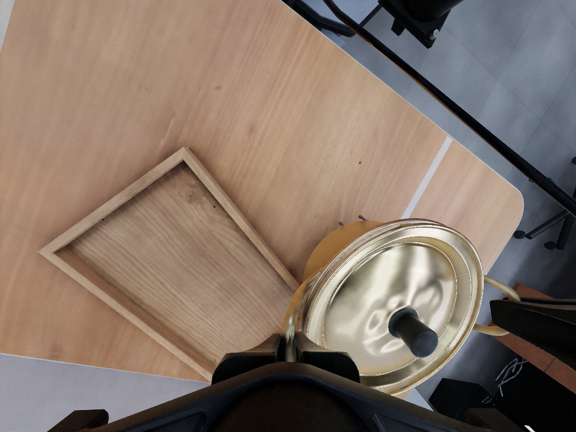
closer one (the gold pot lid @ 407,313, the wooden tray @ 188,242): the gold pot lid
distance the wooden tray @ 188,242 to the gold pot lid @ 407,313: 21.8 cm
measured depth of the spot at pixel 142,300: 24.1 cm
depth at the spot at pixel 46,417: 20.3 cm
